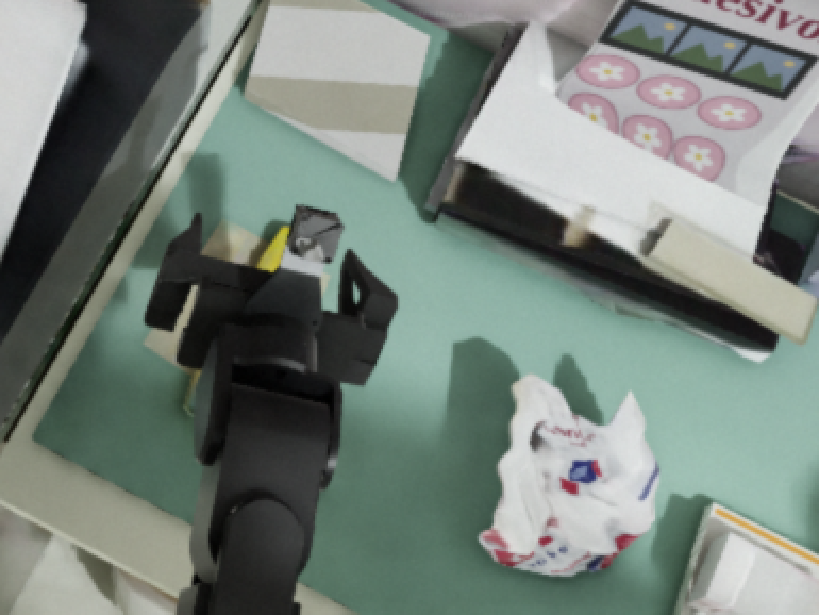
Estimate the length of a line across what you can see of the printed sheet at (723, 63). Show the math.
True span ≈ 15.3 cm
Endpoints: (617, 2), (810, 114)
Span in pixels = √((810 − 617)² + (114 − 2)²) = 223 px
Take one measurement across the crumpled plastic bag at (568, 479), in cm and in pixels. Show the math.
True span ≈ 11.4 cm
Endpoints: (498, 465), (654, 496)
Span in pixels = √((654 − 498)² + (496 − 465)²) = 159 px
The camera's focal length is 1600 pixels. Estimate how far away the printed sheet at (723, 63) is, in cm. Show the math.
Depth = focal length × true span / span in pixels = 1600 × 15.3 / 223 = 109.8 cm
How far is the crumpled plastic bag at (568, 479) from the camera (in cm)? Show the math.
Depth = focal length × true span / span in pixels = 1600 × 11.4 / 159 = 114.7 cm
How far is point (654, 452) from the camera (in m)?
1.171
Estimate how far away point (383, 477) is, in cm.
115.4
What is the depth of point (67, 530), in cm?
113.3
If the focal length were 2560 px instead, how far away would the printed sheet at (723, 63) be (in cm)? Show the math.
Depth = focal length × true span / span in pixels = 2560 × 15.3 / 223 = 175.6 cm
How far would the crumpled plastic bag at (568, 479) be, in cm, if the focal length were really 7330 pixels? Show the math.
Depth = focal length × true span / span in pixels = 7330 × 11.4 / 159 = 525.5 cm
